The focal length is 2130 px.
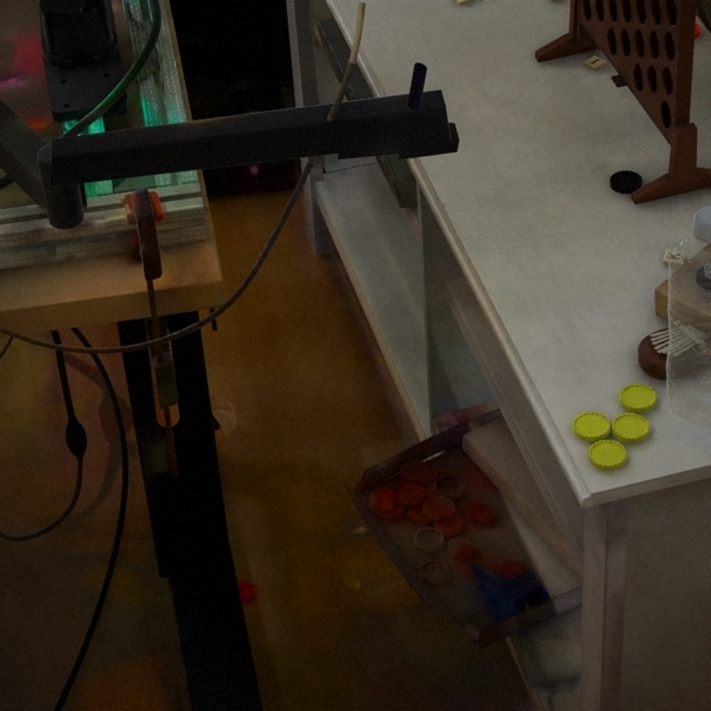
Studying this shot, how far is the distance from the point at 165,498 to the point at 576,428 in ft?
2.158

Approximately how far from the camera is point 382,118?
1.299 m

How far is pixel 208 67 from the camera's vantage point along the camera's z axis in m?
3.196

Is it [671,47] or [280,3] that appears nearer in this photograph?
[671,47]

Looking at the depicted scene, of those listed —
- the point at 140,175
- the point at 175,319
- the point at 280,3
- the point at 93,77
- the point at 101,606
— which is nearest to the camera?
the point at 140,175

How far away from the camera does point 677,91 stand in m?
1.968

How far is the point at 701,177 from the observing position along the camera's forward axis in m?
2.026

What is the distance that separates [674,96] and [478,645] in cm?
59.0

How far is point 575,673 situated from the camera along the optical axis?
2216 mm

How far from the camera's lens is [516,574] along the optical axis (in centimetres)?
222.7

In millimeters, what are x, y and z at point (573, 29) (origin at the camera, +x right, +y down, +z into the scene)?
(226, -338, 2204)

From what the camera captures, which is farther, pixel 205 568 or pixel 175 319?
pixel 205 568

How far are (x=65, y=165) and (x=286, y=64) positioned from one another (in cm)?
192.9

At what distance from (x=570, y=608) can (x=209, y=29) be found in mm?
1288

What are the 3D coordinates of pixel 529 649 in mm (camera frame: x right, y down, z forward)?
(177, 300, 2170)

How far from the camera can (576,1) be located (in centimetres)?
218.2

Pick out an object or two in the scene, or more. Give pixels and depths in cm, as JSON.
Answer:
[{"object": "yellow disc", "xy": [591, 424], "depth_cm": 179.1}, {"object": "brown game rack", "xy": [656, 69], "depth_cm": 200.8}, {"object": "red token", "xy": [441, 504], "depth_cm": 230.4}]

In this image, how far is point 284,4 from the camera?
3110 mm
